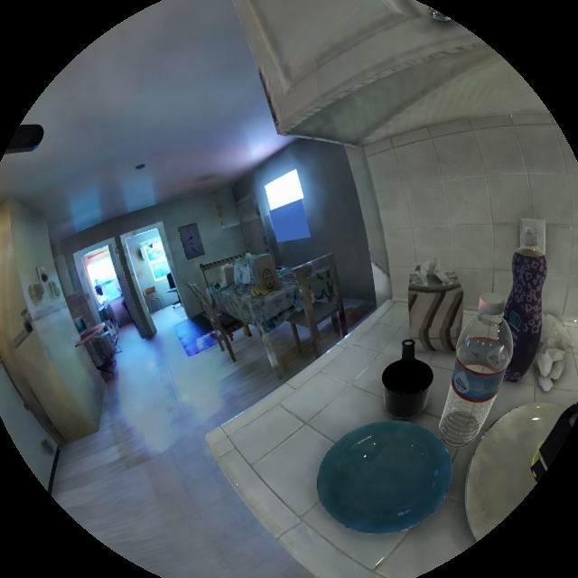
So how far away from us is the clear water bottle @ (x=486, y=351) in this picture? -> 12.8 cm
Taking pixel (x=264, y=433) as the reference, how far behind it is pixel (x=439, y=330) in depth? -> 4.6 cm
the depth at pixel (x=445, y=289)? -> 32.0 cm
